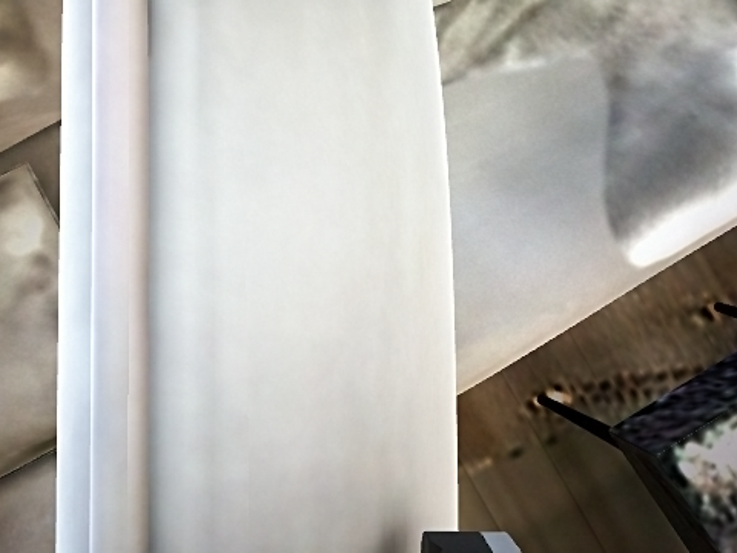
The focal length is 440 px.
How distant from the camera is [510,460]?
3.573ft

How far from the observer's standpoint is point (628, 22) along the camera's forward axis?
2.430ft

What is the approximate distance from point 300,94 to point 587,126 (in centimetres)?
75.7

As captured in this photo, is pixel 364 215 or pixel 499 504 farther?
pixel 499 504

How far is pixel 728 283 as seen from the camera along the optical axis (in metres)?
1.138

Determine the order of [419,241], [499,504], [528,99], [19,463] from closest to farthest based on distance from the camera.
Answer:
1. [419,241]
2. [19,463]
3. [528,99]
4. [499,504]

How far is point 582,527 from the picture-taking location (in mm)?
1098

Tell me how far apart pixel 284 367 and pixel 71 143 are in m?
0.042

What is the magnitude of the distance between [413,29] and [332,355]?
0.272ft

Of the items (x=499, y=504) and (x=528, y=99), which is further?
(x=499, y=504)

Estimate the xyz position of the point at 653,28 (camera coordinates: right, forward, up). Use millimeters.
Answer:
(447, 739, 393)

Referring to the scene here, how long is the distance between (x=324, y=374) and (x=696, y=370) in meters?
1.337

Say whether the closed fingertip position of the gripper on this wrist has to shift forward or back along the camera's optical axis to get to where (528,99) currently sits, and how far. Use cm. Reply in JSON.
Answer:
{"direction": "forward", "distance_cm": 64.7}

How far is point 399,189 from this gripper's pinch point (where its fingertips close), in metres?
0.072

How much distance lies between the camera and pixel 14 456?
57.6 cm

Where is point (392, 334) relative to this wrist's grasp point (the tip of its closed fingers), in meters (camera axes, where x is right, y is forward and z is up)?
(0.016, 0.003, 0.041)

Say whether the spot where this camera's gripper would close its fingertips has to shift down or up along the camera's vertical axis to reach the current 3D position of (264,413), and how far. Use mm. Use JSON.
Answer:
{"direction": "up", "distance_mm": 34}

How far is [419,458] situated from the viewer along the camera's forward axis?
0.312 ft

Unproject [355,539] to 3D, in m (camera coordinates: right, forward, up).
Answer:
(-0.002, 0.070, -0.042)

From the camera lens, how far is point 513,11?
0.738m

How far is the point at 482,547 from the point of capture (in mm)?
74

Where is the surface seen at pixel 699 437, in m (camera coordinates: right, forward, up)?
(0.471, 0.675, -0.230)

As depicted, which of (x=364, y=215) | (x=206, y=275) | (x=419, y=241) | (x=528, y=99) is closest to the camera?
(x=206, y=275)

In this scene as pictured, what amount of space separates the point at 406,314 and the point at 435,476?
0.143 ft

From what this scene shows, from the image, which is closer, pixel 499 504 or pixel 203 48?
pixel 203 48

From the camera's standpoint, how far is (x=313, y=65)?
68mm

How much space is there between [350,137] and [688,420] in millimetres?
825
